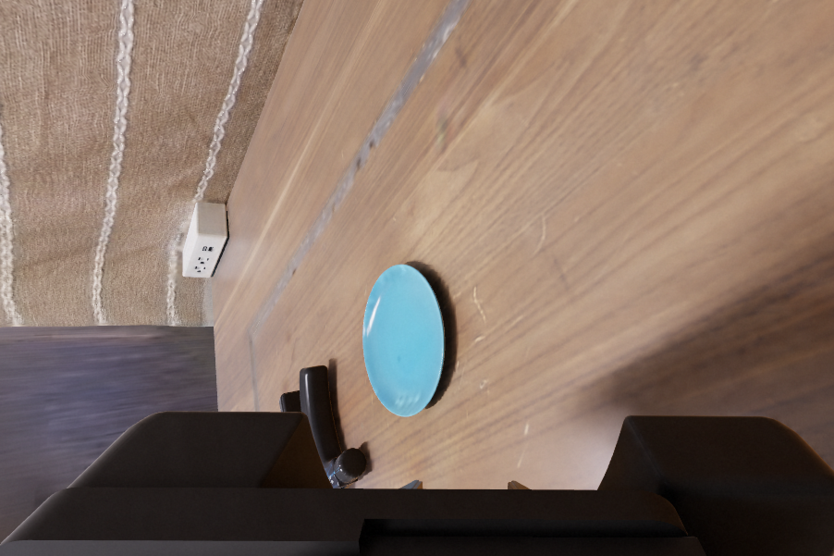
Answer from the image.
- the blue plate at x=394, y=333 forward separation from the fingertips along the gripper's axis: 15.1 cm
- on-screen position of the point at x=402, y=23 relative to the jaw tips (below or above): above
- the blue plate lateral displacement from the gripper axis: left 5.1 cm
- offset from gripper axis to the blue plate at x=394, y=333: left 5.1 cm / down 2.7 cm
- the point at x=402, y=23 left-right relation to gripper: left
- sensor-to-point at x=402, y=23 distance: 31.8 cm
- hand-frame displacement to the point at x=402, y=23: left 4.8 cm / up 17.9 cm / forward 25.4 cm
